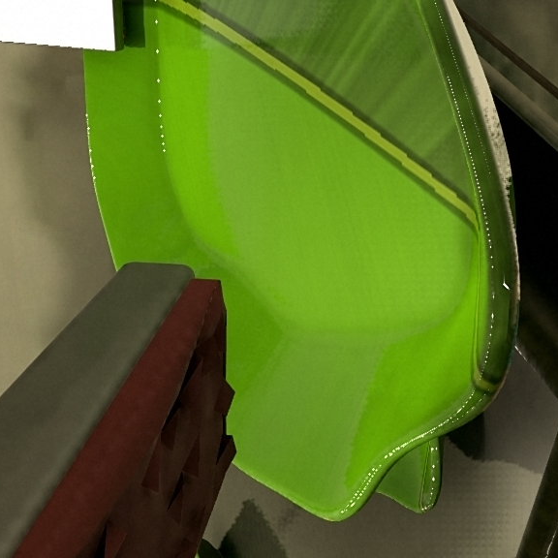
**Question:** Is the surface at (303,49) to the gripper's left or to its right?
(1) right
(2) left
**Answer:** (2) left

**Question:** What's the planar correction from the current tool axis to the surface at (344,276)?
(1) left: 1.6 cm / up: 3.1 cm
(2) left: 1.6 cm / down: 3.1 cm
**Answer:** (2) left: 1.6 cm / down: 3.1 cm

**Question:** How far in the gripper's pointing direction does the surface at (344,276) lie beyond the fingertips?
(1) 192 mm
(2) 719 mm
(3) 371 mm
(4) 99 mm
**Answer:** (4) 99 mm

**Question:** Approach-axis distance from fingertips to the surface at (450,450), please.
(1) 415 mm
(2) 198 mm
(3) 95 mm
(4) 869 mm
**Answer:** (2) 198 mm

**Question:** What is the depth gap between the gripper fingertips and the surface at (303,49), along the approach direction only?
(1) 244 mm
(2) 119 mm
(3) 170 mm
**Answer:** (2) 119 mm

